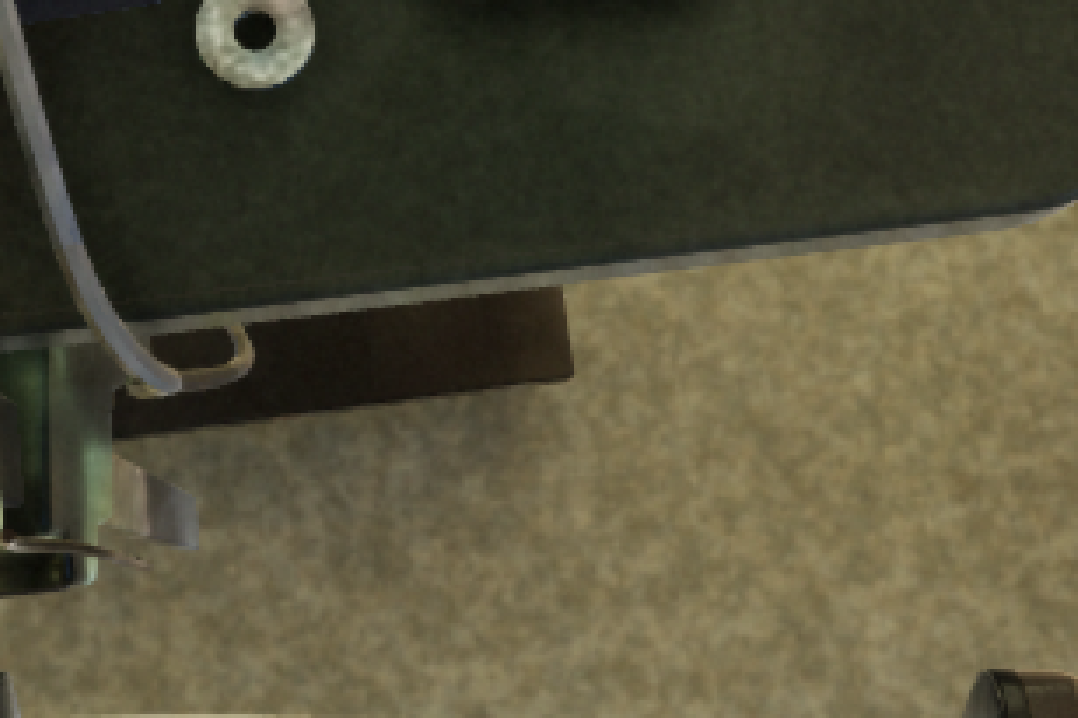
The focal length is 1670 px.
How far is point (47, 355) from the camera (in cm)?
30.2
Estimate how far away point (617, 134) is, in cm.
26.9
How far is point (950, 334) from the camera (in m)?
1.039
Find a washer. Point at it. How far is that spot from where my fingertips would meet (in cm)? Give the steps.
Where the fingertips would meet: pixel (492, 654), depth ≈ 12.6 cm
Washer: pixel (295, 57), depth ≈ 26.6 cm
Forward = object depth − fingertip depth = 26.6 − 12.6 = 14.0 cm
Right of the fingertips ≈ -2.6 cm
Down from the fingertips ≈ -7.3 cm
Total distance = √(forward² + right² + down²) = √(14.0² + (-2.6)² + (-7.3)²) = 16.0 cm
